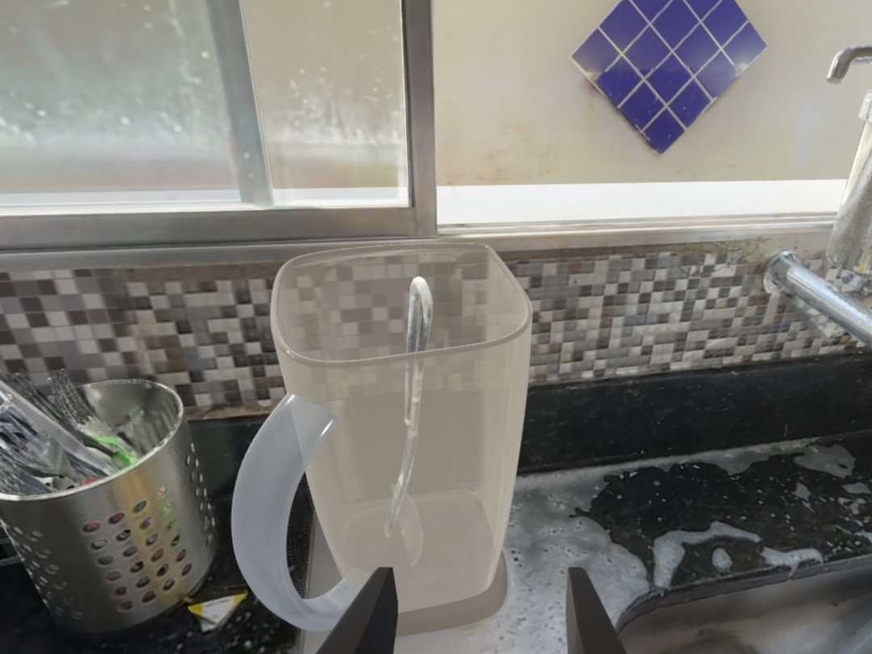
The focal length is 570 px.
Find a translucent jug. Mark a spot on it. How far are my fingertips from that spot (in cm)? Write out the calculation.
Where the fingertips would meet: pixel (481, 585), depth ≈ 11.7 cm
Translucent jug: pixel (423, 449), depth ≈ 31.9 cm
Ahead = object depth - fingertip depth = 31.9 - 11.7 = 20.2 cm
Right of the fingertips ≈ -4.5 cm
Down from the fingertips ≈ 2.5 cm
Total distance = sqrt(ahead^2 + right^2 + down^2) = sqrt(20.2^2 + (-4.5)^2 + 2.5^2) = 20.8 cm
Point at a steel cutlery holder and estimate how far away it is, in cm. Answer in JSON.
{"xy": [103, 580], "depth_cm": 36.1}
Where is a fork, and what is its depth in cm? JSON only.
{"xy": [87, 426], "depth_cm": 39.3}
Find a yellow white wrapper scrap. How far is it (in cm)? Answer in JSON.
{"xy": [220, 609], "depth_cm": 40.2}
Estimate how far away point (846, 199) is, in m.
0.43
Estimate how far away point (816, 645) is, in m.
0.53
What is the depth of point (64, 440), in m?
0.37
